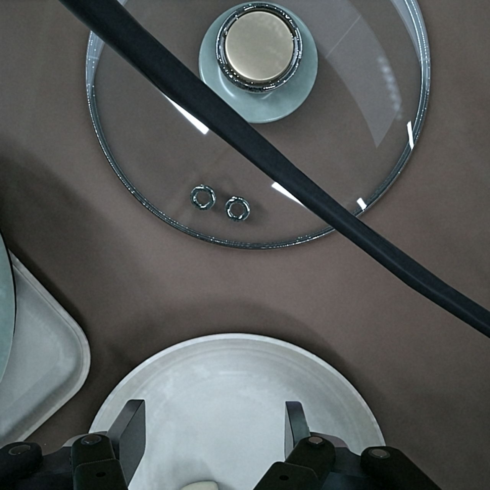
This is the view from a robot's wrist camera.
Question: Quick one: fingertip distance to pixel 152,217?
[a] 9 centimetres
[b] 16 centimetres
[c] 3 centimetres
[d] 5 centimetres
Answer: [b] 16 centimetres

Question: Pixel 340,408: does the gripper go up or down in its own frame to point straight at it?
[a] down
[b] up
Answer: [a] down

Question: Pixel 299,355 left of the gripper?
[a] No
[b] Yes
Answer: [a] No

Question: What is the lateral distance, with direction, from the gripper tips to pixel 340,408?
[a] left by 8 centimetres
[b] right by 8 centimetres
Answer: [b] right by 8 centimetres

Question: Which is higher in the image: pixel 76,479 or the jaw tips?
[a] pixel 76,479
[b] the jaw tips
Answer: [b] the jaw tips

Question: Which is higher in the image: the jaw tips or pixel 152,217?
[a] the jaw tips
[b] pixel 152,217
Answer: [b] pixel 152,217

